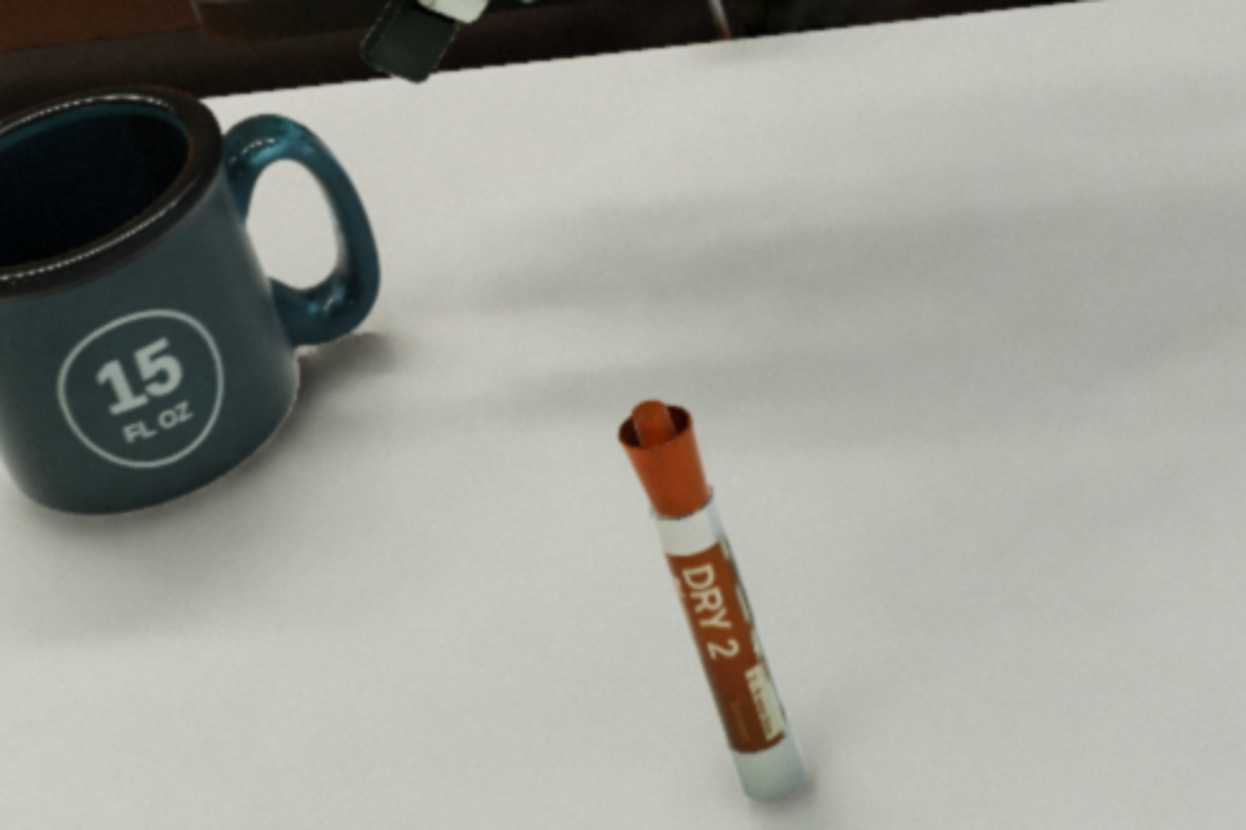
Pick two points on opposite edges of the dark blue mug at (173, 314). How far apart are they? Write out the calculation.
Actual span ≈ 12.7 cm
Edge pixels: (60, 97), (248, 458)
Span in the image = √((248 − 60)² + (458 − 97)²) = 407 px
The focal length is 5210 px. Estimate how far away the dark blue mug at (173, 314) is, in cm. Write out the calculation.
Distance from the camera = focal length × actual span ÷ span in the image = 5210 × 12.7 ÷ 407 = 162.6 cm
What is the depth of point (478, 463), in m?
1.522
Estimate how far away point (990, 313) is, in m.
1.503
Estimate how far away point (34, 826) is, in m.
1.440
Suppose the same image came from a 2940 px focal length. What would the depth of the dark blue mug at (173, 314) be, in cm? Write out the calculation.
Distance from the camera = focal length × actual span ÷ span in the image = 2940 × 12.7 ÷ 407 = 91.7 cm
